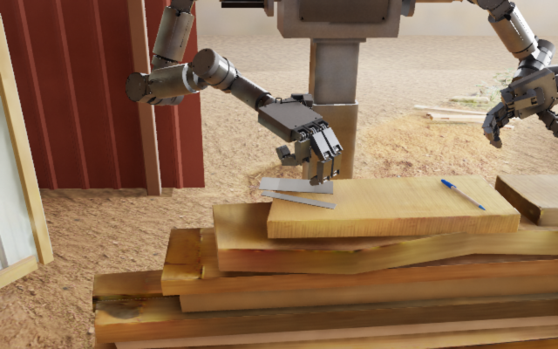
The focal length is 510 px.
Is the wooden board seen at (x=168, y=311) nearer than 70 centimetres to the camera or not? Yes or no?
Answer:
No
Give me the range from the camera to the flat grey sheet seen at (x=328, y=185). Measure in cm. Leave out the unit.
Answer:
115.0
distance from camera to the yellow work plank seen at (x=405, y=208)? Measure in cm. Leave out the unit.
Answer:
105.9
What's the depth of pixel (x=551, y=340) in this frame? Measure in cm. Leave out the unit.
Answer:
113.0
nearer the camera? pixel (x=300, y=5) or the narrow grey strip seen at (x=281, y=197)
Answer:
narrow grey strip seen at (x=281, y=197)
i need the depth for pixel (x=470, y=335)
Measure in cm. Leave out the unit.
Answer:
113.9
